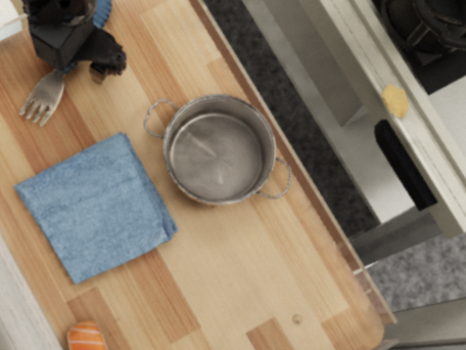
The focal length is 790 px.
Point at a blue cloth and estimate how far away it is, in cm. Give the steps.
Pixel: (93, 182)
Endpoints: (68, 157), (126, 262)
Apparent size = √((126 − 68)² + (262 − 157)²) = 120 px
Physical size ≈ 10.6 cm
Depth = focal length × physical size / apparent size = 790 × 10.6 / 120 = 69.8 cm
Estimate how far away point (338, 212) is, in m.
1.26
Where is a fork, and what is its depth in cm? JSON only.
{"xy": [40, 93], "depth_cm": 69.7}
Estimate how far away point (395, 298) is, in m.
1.25
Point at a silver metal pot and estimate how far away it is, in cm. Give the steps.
Pixel: (216, 167)
Endpoints: (212, 94), (224, 204)
Apparent size = √((224 − 212)² + (204 − 94)²) = 111 px
Physical size ≈ 9.8 cm
Depth = focal length × physical size / apparent size = 790 × 9.8 / 111 = 69.7 cm
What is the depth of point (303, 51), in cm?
105.9
